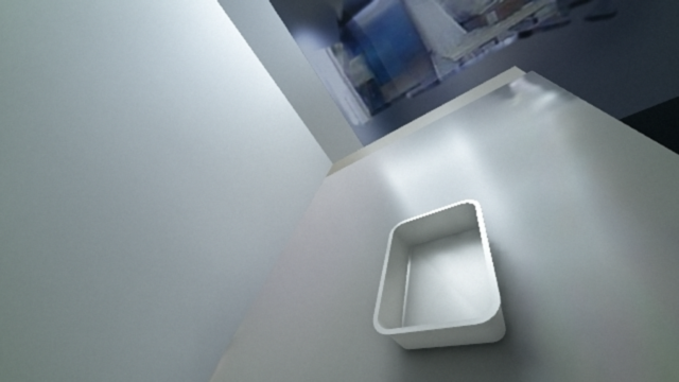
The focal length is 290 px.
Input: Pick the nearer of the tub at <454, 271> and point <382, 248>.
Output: The tub at <454, 271>
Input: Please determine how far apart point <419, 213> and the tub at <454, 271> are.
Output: 6.5 inches
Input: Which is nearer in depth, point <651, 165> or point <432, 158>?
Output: Point <651, 165>
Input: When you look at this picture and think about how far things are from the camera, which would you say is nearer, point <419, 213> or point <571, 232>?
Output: Point <571, 232>
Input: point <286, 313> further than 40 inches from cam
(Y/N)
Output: N
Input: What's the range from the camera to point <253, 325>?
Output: 21.6 inches
